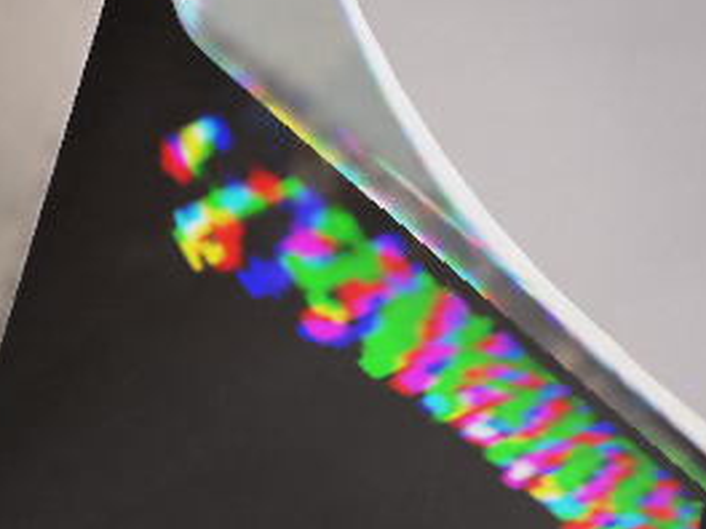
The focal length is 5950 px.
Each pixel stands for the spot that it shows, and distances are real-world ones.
the point at (431,185) → the point at (148,263) length: 1.5 inches
farther of the point at (616,4) and the point at (431,185): the point at (616,4)
the point at (156,287) depth estimate: 20.7 inches
the point at (148,263) camera range: 20.7 inches
the point at (357,108) distance to camera: 19.5 inches
viewer distance to the point at (217,308): 20.6 inches
measured depth of the point at (14,479): 21.5 inches
